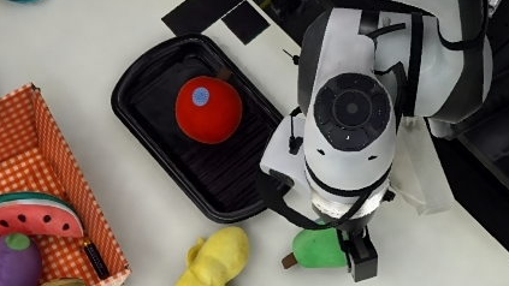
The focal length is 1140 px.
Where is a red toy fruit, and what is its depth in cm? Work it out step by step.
Pixel: (209, 102)
Opposite edges: (197, 76), (219, 142)
Span in the image = √((219 - 197)² + (142 - 76)²) = 70 px
Physical span ≈ 8.3 cm
Depth = focal length · physical span / span in the image = 1140 · 8.3 / 70 = 135.2 cm
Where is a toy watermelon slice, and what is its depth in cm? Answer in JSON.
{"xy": [17, 214], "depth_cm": 132.9}
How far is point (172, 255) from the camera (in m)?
1.374
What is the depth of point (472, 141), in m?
1.340
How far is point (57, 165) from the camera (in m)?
1.369
